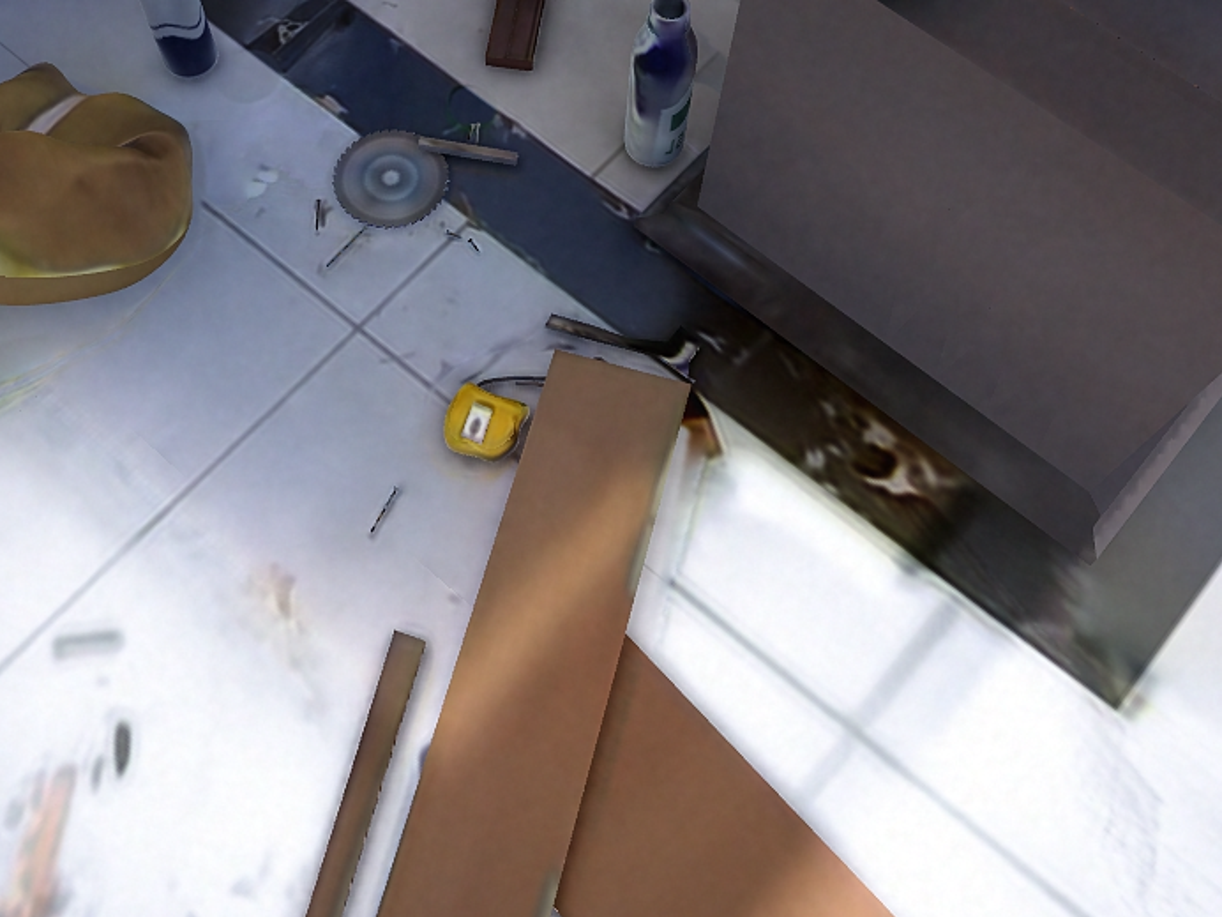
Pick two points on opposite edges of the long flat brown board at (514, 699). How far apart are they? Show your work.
Real size ≈ 13.4 cm
Edge pixels: (450, 679), (600, 726)
Apparent size = sqrt((600 - 450)^2 + (726 - 679)^2) = 157 px
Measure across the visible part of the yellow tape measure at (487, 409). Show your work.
Real size ≈ 6.9 cm
Edge pixels: (455, 395), (522, 424)
Apparent size = sqrt((522 - 455)^2 + (424 - 395)^2) = 73 px
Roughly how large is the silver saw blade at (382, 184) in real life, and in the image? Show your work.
Real size ≈ 11.0 cm
Edge pixels: (346, 212), (428, 150)
Apparent size = sqrt((428 - 346)^2 + (212 - 150)^2) = 103 px
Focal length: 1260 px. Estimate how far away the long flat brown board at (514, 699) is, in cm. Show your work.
Distance = focal length * real size / apparent size = 1260 * 13.4 / 157 = 107.5 cm
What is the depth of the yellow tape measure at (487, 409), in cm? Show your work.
Distance = focal length * real size / apparent size = 1260 * 6.9 / 73 = 119.1 cm
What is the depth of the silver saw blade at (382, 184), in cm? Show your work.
Distance = focal length * real size / apparent size = 1260 * 11.0 / 103 = 134.6 cm
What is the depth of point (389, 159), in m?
1.310
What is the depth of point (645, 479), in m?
1.149
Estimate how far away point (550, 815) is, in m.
1.050
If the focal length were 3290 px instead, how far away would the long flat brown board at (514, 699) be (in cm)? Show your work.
Distance = focal length * real size / apparent size = 3290 * 13.4 / 157 = 280.8 cm
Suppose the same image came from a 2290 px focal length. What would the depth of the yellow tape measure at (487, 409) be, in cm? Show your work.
Distance = focal length * real size / apparent size = 2290 * 6.9 / 73 = 216.5 cm
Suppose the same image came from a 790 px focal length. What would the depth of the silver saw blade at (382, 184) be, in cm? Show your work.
Distance = focal length * real size / apparent size = 790 * 11.0 / 103 = 84.4 cm
